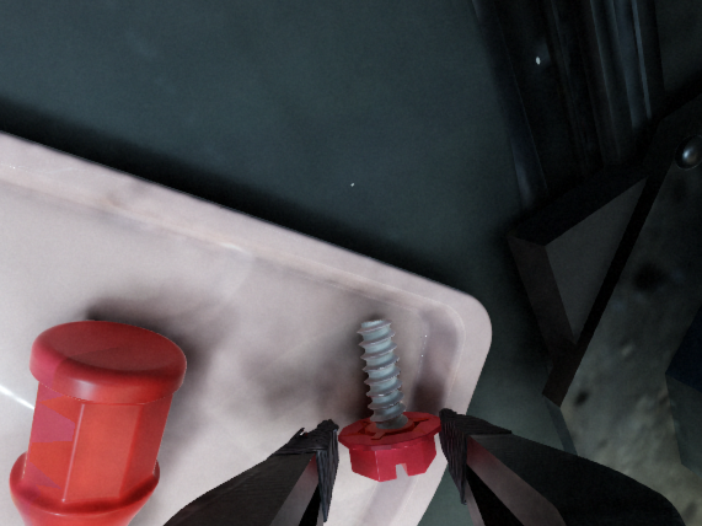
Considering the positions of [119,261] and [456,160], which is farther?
[456,160]

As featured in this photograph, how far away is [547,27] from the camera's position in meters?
0.136

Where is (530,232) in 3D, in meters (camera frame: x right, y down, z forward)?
(0.052, -0.007, 0.126)

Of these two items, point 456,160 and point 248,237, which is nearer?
point 248,237

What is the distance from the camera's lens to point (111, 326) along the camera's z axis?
0.377ft

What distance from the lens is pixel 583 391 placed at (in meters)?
0.127

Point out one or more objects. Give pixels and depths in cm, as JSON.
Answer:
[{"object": "red toy screw", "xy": [373, 454], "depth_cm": 12.0}, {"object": "red toy bottle", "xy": [78, 483], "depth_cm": 9.6}]

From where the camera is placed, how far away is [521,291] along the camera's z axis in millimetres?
157

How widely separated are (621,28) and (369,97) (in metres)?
0.072

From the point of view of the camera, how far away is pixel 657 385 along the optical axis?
0.447 ft

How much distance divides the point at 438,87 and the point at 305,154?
0.042m

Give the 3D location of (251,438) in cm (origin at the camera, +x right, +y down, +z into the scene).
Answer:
(-3.2, 5.8, 13.7)

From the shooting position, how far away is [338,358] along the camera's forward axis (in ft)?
0.459

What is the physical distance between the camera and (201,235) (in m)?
0.115

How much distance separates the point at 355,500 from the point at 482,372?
70 mm

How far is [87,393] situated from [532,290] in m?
0.122

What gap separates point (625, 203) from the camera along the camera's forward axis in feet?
0.393
